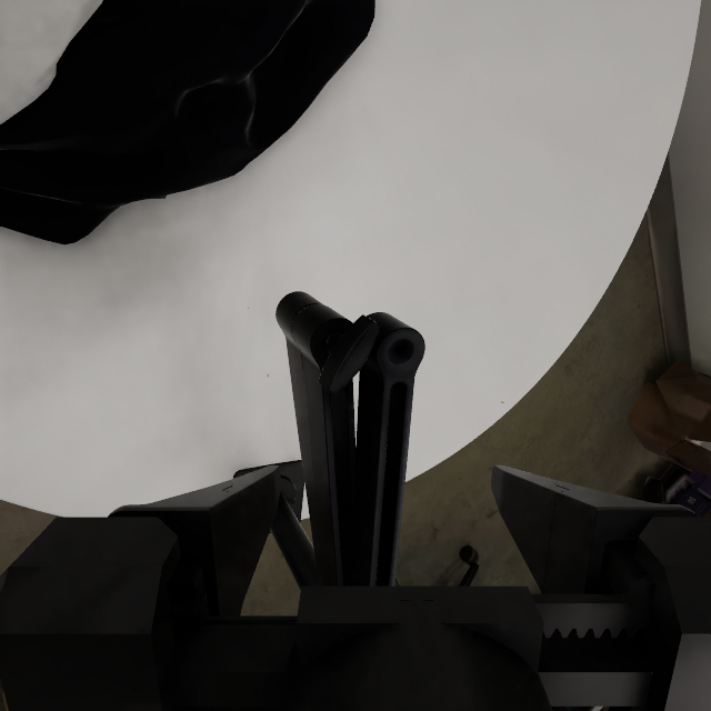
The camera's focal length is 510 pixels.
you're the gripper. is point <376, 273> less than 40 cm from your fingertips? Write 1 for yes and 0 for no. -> 1
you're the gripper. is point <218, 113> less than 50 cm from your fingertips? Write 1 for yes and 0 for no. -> 1
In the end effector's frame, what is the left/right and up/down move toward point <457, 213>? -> right 9.0 cm / up 9.5 cm
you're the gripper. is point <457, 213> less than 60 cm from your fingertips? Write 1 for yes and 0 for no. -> 1
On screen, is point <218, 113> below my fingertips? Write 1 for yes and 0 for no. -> 0
